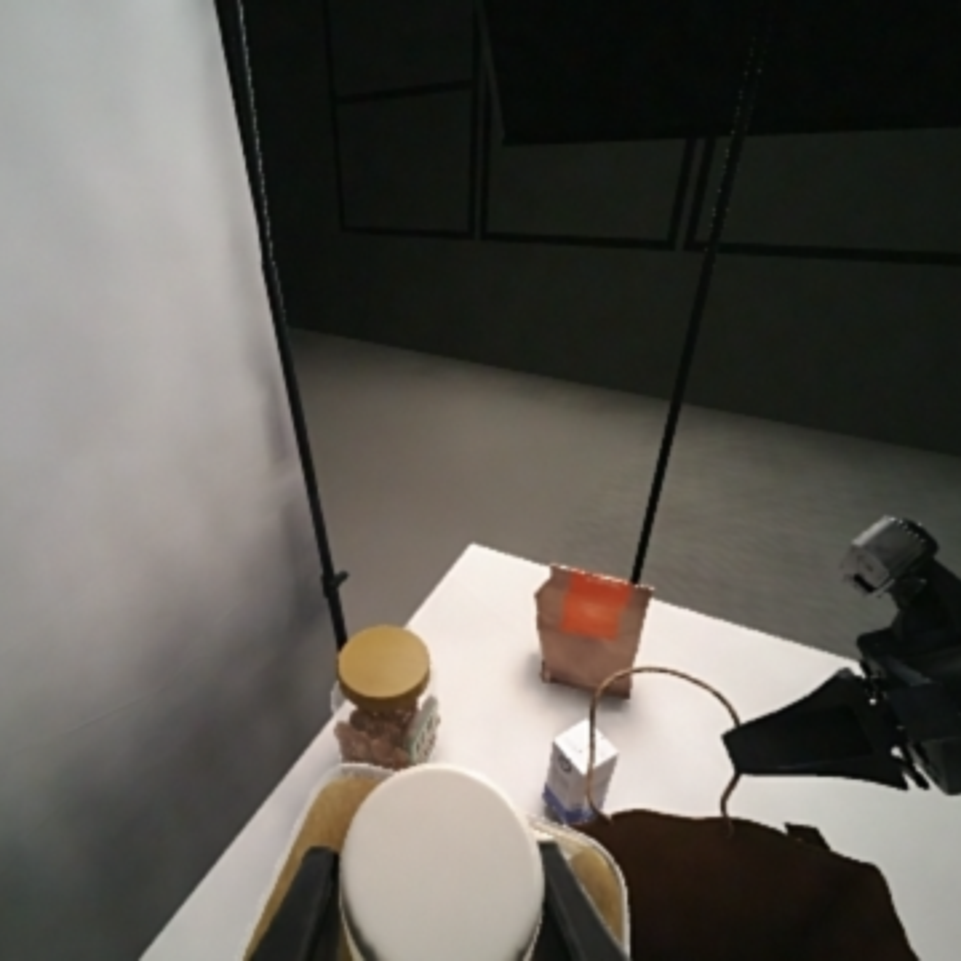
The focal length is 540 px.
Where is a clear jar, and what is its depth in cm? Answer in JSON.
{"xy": [369, 666], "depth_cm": 52.8}
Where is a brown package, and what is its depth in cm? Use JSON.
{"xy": [575, 642], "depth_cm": 65.8}
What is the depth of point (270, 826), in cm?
54.9
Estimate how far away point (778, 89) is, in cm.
99.7
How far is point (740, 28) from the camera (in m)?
0.972
